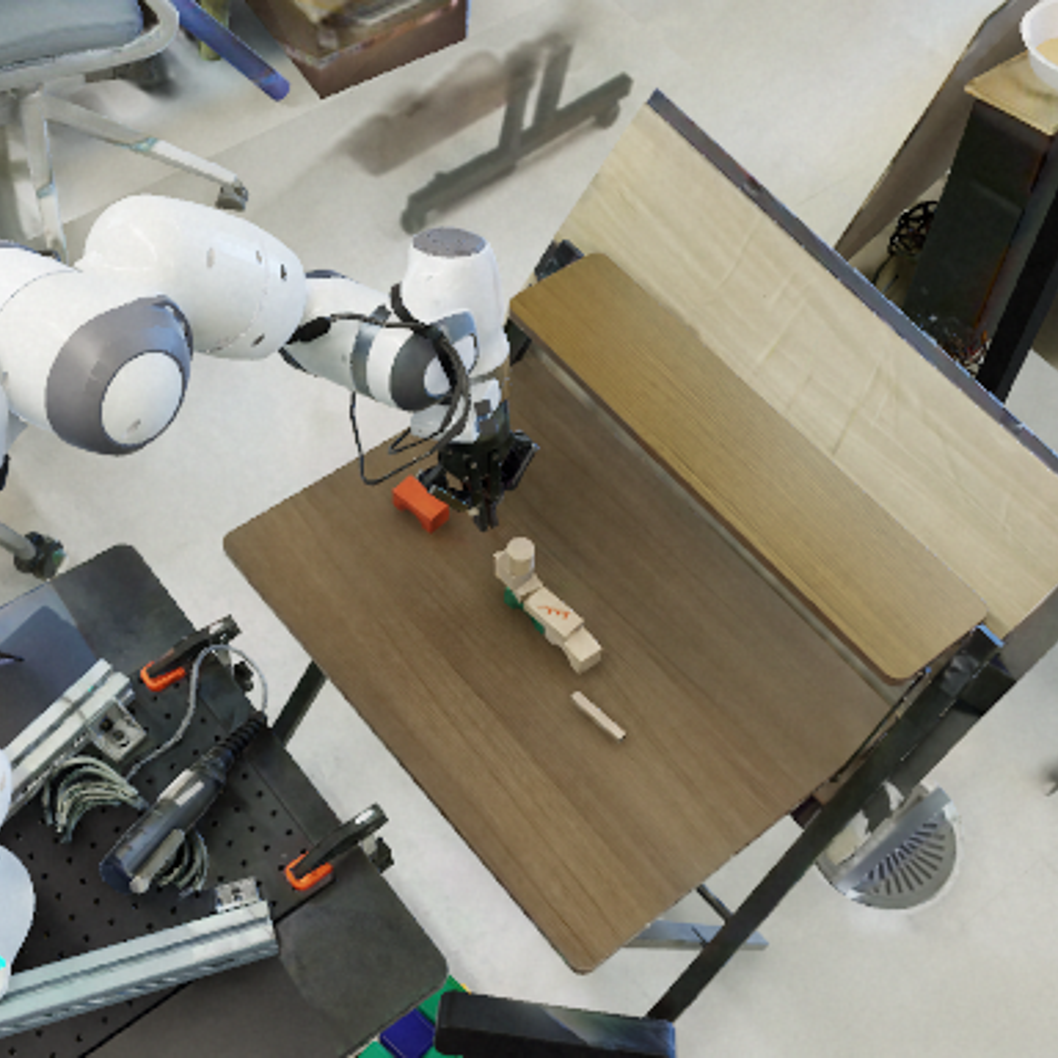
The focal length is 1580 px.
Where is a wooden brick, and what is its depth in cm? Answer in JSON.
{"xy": [555, 624], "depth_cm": 167.1}
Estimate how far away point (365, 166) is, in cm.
307.6
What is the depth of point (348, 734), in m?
2.394
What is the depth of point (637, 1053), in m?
1.128
